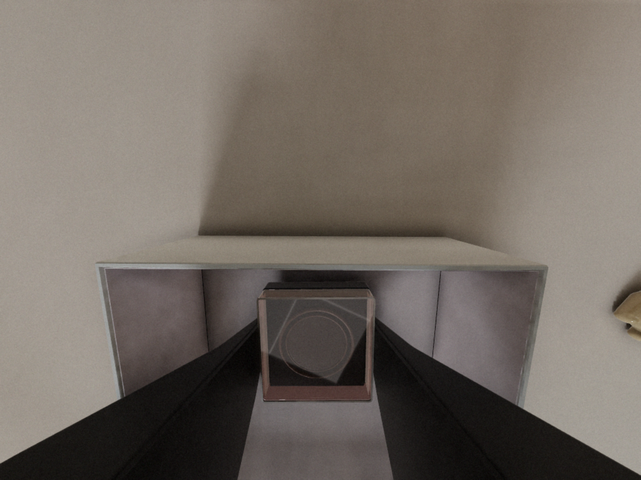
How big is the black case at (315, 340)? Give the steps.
Real span ~ 4.5 cm
Opposite edges: (315, 282), (316, 402)
Span in pixels = sqrt((316 - 315)**2 + (402 - 282)**2) = 120 px
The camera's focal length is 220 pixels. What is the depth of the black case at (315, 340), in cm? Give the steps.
Distance = focal length * real span / span in pixels = 220 * 4.5 / 120 = 8.2 cm
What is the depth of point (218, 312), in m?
0.11
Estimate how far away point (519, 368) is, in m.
0.06
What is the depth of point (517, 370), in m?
0.06
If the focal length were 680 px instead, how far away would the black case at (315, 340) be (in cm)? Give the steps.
Distance = focal length * real span / span in pixels = 680 * 4.5 / 120 = 25.5 cm
